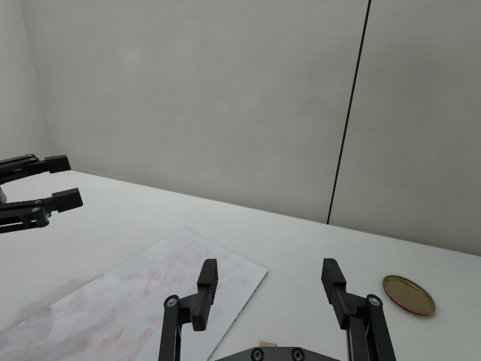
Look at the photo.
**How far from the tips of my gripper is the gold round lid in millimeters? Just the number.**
319

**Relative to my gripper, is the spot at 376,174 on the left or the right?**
right

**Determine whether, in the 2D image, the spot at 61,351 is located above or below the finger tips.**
below

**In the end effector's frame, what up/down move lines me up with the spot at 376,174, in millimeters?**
down by 49

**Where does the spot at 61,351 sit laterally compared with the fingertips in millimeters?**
left by 218

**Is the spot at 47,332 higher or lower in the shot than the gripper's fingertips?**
lower

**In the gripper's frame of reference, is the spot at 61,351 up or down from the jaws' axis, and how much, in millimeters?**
down by 146

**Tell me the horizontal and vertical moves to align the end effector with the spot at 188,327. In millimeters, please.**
left by 94; down by 156

